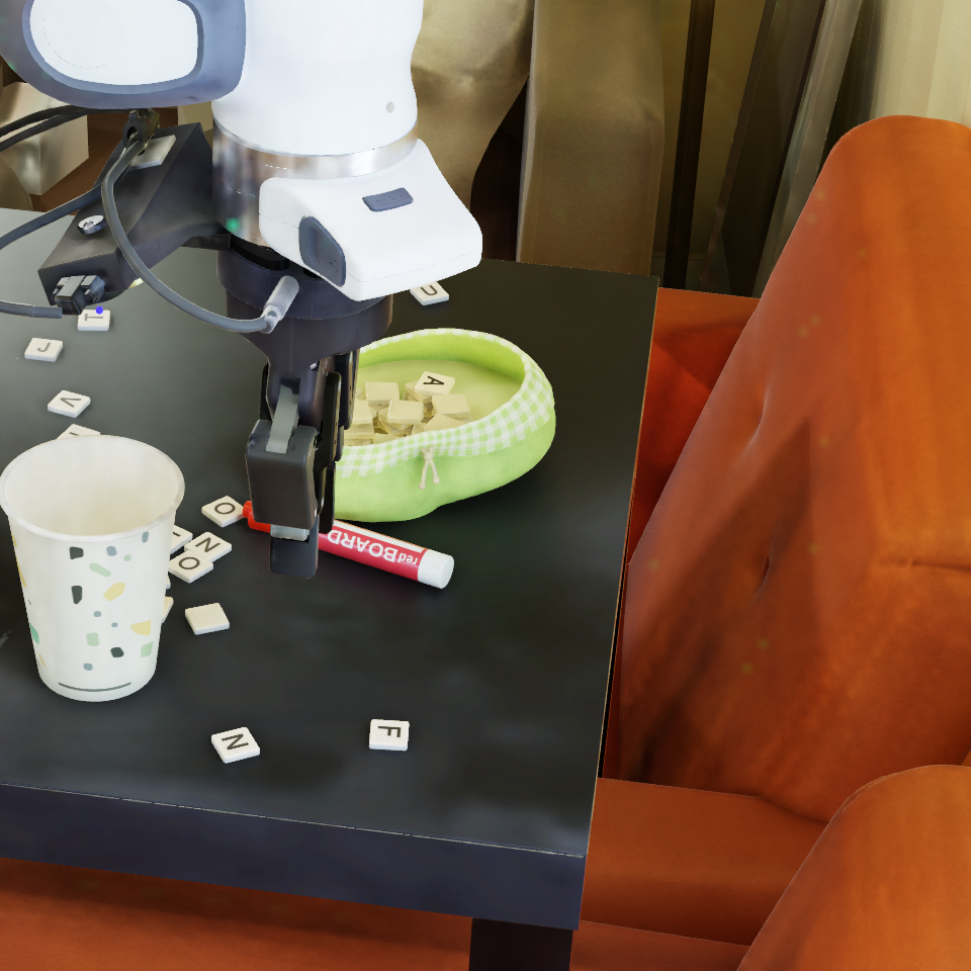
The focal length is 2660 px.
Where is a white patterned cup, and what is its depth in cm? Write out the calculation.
Position in the image: (111, 523)
Endpoints: (57, 692), (99, 434)
Apparent size = √((99 - 57)² + (692 - 434)²) = 261 px
True size ≈ 12.9 cm
Depth = focal length · true size / apparent size = 2660 · 12.9 / 261 = 131.5 cm
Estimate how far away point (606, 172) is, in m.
2.323
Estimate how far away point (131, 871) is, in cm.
128.6
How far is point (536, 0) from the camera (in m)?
2.554
